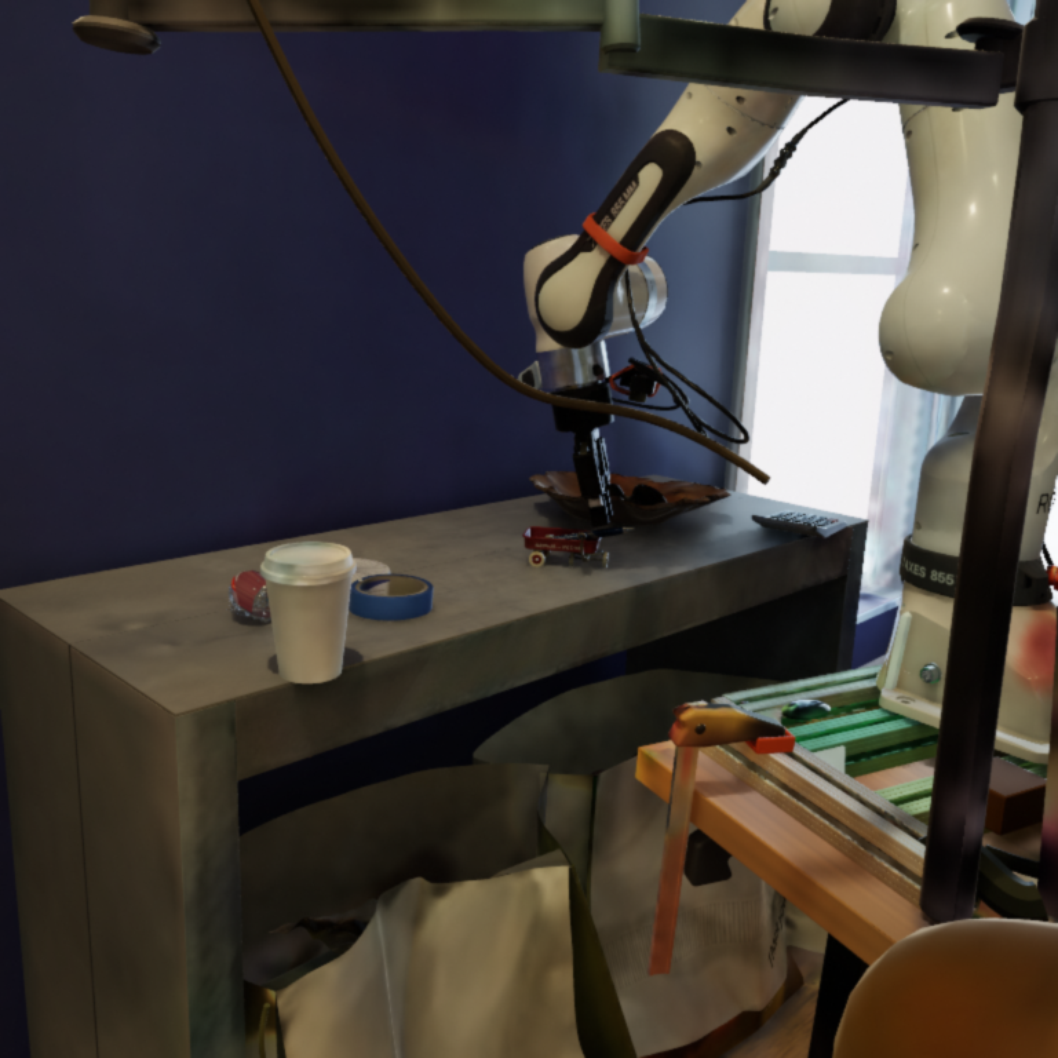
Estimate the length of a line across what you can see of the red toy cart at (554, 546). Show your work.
Physical span ~ 9.7 cm
Edge pixels: (525, 546), (599, 546)
Span in the image = 599 - 525 = 74 px
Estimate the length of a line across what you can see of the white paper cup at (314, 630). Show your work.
Physical span ~ 6.7 cm
Edge pixels: (272, 632), (345, 629)
Span in the image = sqrt((345 - 272)**2 + (632 - 629)**2) = 73 px
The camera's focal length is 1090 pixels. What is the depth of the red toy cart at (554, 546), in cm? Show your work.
Distance = focal length * physical span / span in the image = 1090 * 9.7 / 74 = 142.9 cm
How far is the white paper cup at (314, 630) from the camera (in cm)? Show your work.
Distance = focal length * physical span / span in the image = 1090 * 6.7 / 73 = 100.0 cm
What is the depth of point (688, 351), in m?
2.132
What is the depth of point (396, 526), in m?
1.605
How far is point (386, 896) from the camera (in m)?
1.235
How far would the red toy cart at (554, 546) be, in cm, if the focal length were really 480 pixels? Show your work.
Distance = focal length * physical span / span in the image = 480 * 9.7 / 74 = 62.9 cm
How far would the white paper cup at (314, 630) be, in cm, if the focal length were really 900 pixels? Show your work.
Distance = focal length * physical span / span in the image = 900 * 6.7 / 73 = 82.6 cm
